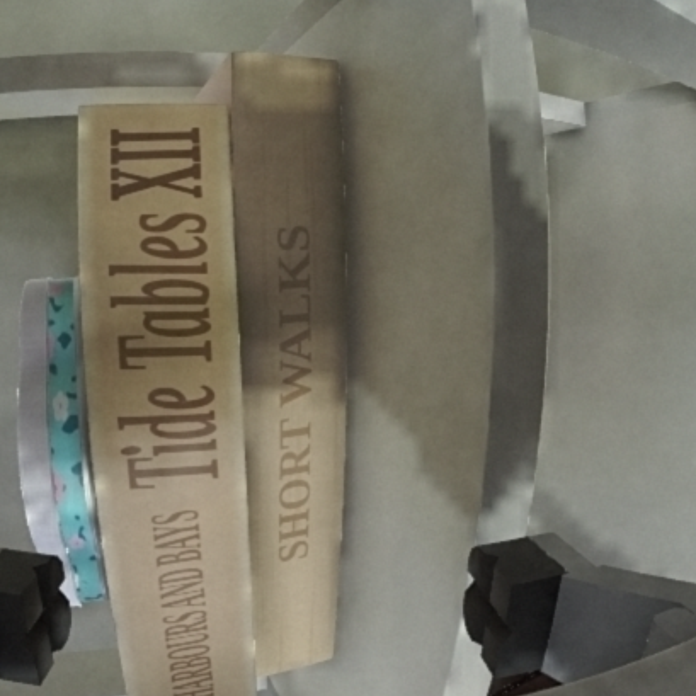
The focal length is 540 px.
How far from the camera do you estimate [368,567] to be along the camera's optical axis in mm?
154

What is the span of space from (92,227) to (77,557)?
0.097 m

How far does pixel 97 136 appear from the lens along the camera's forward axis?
0.382 ft

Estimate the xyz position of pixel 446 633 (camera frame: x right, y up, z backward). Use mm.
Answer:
(26, -69, -119)

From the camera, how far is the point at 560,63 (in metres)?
0.380

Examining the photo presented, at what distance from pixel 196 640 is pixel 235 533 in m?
0.036

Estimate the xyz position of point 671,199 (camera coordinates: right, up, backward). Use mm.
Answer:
(188, 77, -266)

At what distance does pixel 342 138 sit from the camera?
146 mm

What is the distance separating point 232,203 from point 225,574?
0.101m

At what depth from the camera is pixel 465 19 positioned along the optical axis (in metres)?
0.093

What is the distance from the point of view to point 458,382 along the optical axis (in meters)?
0.113

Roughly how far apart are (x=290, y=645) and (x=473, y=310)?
0.440 feet

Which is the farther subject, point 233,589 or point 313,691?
point 313,691

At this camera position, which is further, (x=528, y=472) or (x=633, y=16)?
(x=633, y=16)

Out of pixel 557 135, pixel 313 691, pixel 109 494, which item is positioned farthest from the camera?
pixel 557 135

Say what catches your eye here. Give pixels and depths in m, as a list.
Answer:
- tan book [199,574]: 0.136 m
- flower-shaped box [46,521]: 0.120 m

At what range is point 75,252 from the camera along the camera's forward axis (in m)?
0.248

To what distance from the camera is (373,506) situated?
0.150m
